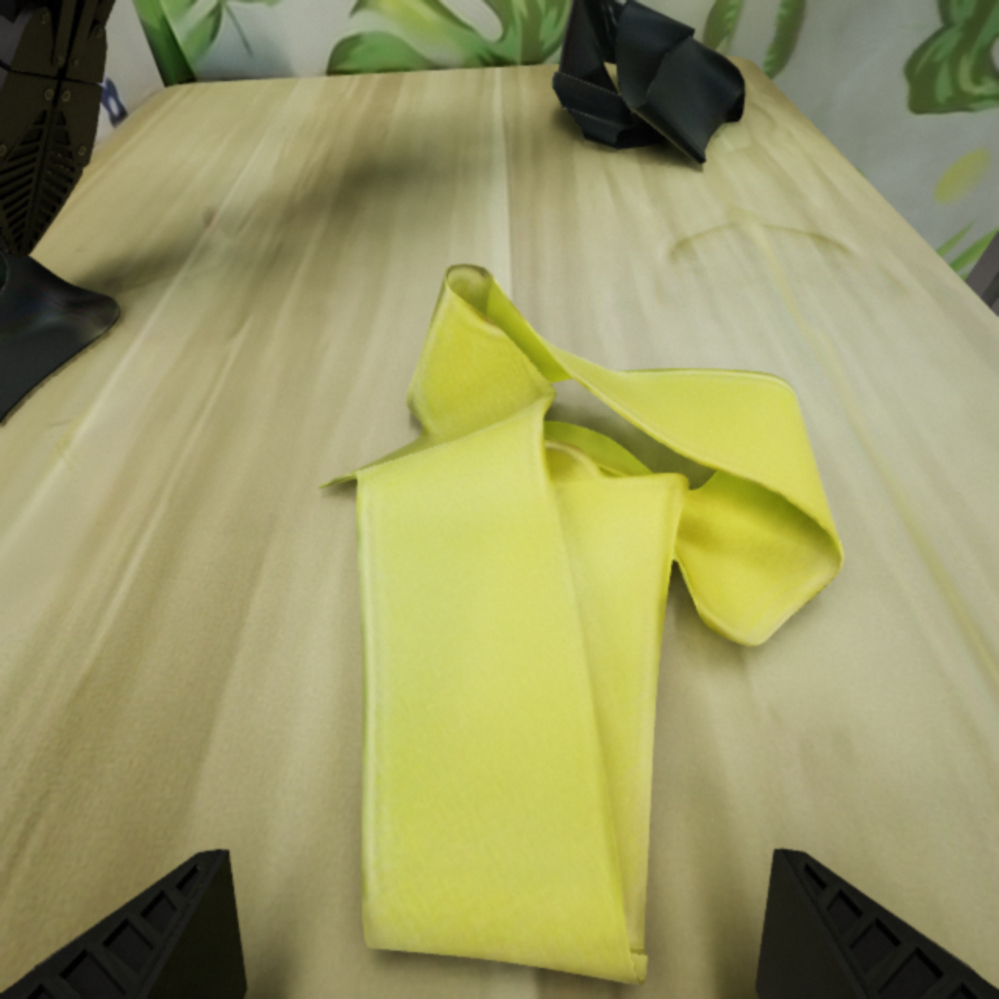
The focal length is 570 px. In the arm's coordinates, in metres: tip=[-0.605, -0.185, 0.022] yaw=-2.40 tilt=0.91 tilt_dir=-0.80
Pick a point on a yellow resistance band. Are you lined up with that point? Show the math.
Yellow resistance band: pixel (536, 690)
Spot straight below the gripper: (503, 865)
Offset right in the picture ≈ 0.007 m
Offset up in the picture ≈ 0.031 m
Picture right, in the arm's axes = (cos(yaw), sin(yaw)) = (cos(-2.40), sin(-2.40)) = (-0.737, -0.675)
Picture up, in the arm's axes = (-sin(yaw), cos(yaw)) = (0.675, -0.737)
Move = offset right × picture right + offset up × picture up = 0.007 × (-0.737, -0.675) + 0.031 × (0.675, -0.737) = (0.016, -0.028) m
Goal = tip + move = (-0.605, -0.185) + (0.016, -0.028) = (-0.589, -0.213) m
Length of the move = √(0.016² + (-0.028)²) = 0.032 m
Lined up (within 0.02 m)? 0.032 ≥ 0.02, so no
